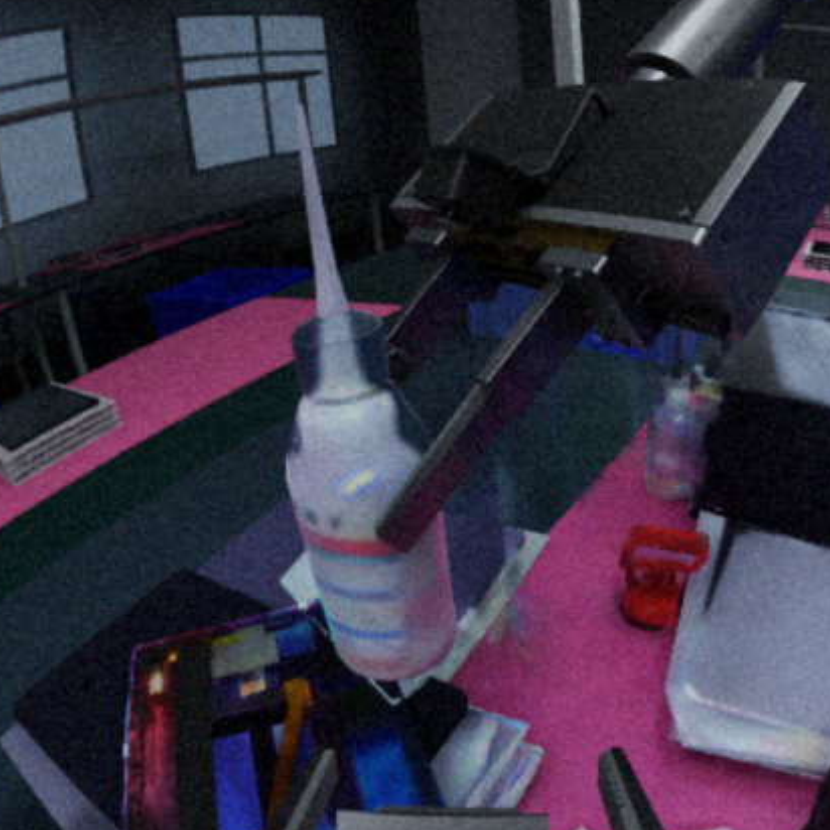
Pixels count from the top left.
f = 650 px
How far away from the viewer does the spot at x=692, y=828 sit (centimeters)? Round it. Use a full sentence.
The spot at x=692, y=828 sits 32 centimeters from the camera.

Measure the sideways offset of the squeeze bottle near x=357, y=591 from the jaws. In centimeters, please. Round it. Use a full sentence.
The off-center distance of the squeeze bottle near x=357, y=591 from the gripper centerline is 4 centimeters to the left.

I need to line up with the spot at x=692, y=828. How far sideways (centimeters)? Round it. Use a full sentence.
The lateral move that lines the hand up with the spot at x=692, y=828 is 12 centimeters to the right.

